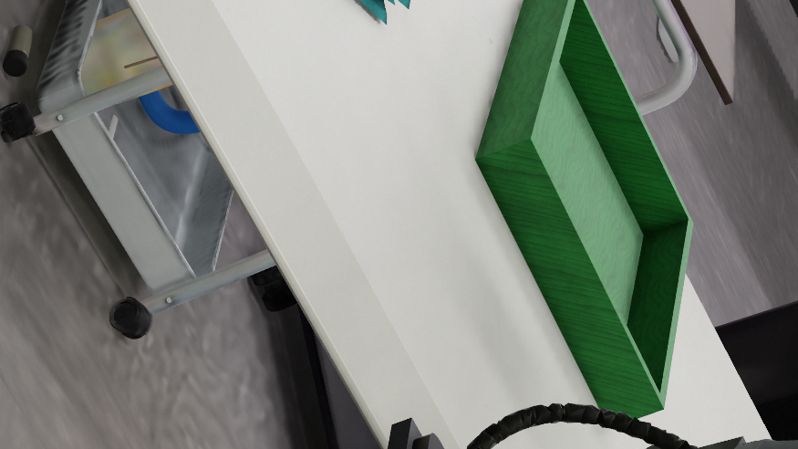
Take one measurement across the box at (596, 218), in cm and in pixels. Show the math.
Real span ≈ 24.8 cm
Opposite edges: (511, 40), (670, 370)
Span in the image = √((670 - 511)² + (370 - 40)²) = 366 px
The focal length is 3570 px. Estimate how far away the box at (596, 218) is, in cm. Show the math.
Distance from the camera = focal length · real span / span in the image = 3570 · 24.8 / 366 = 241.9 cm
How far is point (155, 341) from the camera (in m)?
3.731
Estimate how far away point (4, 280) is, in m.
3.439
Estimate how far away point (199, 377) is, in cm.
380.7
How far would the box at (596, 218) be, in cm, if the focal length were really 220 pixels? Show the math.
Distance from the camera = focal length · real span / span in the image = 220 · 24.8 / 366 = 14.9 cm
